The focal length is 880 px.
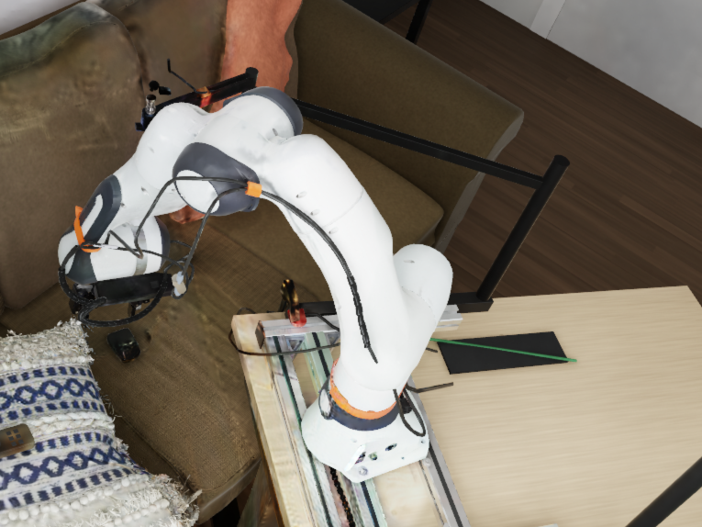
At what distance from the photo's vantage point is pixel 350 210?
1155mm

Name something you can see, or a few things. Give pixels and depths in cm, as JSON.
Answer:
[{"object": "orange cloth", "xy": [260, 41], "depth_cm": 223.9}]

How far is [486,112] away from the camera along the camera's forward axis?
2344 mm

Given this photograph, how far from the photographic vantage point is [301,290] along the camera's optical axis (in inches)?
82.36

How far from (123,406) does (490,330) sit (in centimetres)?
76.1

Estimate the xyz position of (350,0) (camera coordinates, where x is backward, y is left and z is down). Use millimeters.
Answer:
(-2682, 3, -804)

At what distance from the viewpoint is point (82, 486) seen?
1362mm

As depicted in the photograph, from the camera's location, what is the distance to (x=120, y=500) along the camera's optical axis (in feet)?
4.481

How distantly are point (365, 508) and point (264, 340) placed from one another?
0.357 metres

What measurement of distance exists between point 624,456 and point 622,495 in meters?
0.086

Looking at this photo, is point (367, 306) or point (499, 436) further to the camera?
point (499, 436)

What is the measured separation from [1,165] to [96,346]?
422 millimetres

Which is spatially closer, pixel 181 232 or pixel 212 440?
pixel 212 440

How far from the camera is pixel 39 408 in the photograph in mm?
1431

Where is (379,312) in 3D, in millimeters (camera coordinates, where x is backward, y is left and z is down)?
(-1181, -38, 65)

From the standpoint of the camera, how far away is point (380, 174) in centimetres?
244.0

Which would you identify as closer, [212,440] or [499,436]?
[499,436]

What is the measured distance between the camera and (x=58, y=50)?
6.112 feet
